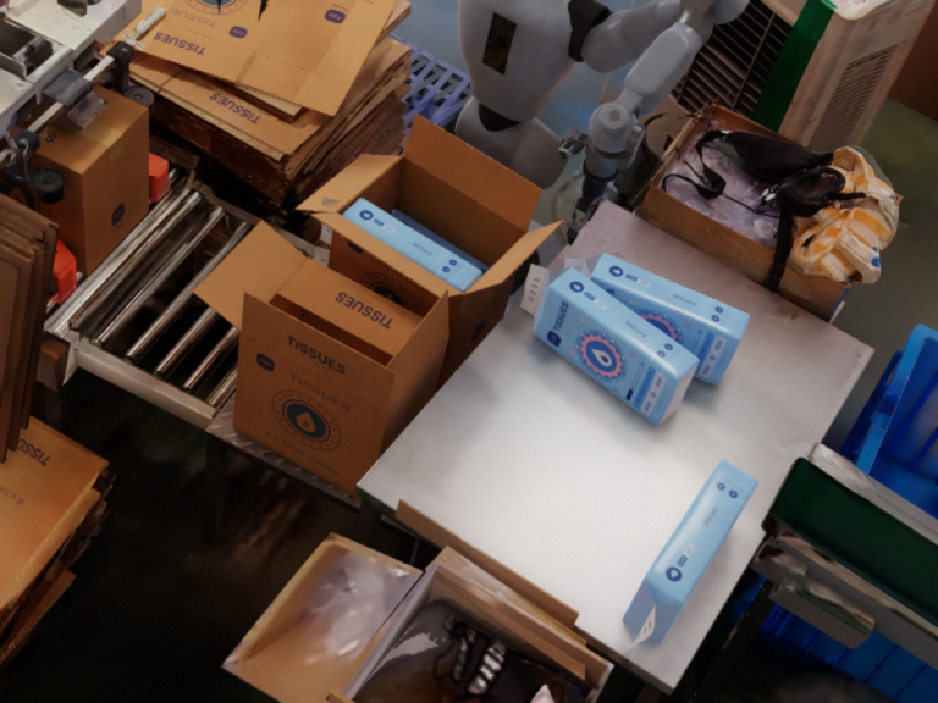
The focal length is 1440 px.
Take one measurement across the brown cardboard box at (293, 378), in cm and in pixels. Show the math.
True size ≈ 42.2 cm
Opposite edges: (258, 441), (349, 279)
Apparent size = sqrt((349 - 258)^2 + (441 - 279)^2) = 186 px
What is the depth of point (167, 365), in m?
3.283
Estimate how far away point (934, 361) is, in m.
3.803
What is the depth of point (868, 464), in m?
3.465
